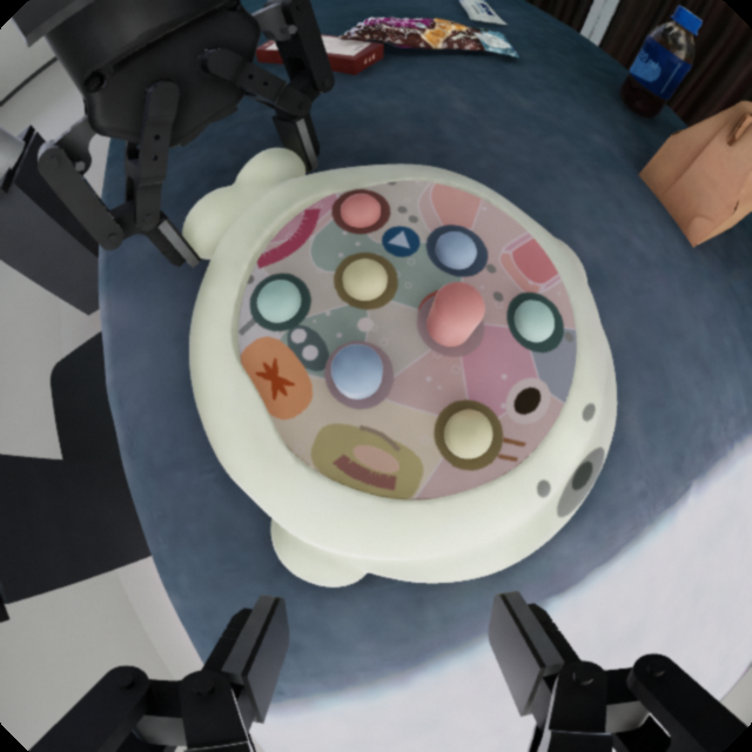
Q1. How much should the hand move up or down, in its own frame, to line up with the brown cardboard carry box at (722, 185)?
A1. up 8.9 inches

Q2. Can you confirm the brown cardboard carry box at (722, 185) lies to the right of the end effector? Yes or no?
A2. yes

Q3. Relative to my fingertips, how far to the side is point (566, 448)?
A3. right 2.8 inches

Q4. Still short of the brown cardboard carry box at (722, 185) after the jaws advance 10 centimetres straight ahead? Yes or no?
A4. no

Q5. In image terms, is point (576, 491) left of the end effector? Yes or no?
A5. no

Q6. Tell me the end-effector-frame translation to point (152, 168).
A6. left 3.8 inches, up 6.4 inches, forward 0.7 inches

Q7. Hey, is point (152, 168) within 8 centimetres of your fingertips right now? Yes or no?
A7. no

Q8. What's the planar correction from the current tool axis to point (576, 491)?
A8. right 3.4 inches, up 1.0 inches

